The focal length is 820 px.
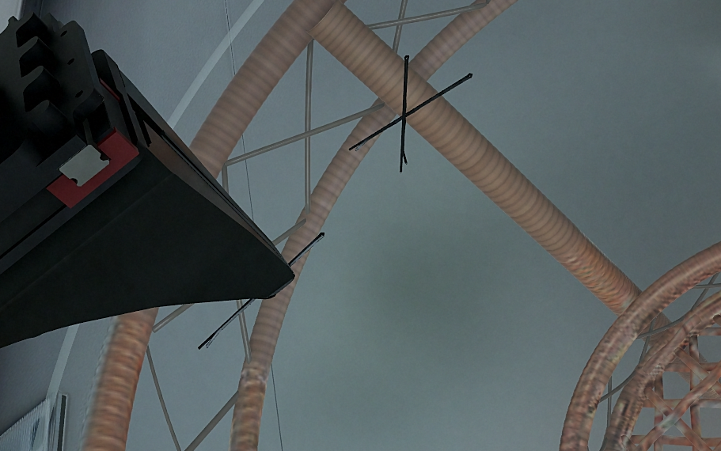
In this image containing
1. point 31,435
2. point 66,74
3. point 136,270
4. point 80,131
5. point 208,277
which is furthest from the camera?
point 31,435

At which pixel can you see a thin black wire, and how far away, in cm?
(404, 122), 30.4 cm

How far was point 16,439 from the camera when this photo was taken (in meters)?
1.410

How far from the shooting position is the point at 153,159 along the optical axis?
198 mm

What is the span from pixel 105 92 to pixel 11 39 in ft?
0.136

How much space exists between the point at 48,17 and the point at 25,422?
1341 millimetres

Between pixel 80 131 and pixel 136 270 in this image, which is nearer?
pixel 80 131

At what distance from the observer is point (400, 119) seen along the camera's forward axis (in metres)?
0.310

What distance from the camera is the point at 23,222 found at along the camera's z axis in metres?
0.189

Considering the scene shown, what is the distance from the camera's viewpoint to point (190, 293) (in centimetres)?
24.7

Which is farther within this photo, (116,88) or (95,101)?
(116,88)

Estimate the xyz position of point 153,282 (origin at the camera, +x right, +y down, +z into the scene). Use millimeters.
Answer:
(-59, 16, 233)

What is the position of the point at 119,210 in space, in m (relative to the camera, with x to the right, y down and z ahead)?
(-0.059, -0.004, 0.203)

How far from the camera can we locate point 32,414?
1.416 metres

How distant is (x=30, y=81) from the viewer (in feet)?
0.642

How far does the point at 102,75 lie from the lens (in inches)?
8.63

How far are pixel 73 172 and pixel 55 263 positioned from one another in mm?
33

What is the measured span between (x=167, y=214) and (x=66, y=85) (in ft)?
0.133
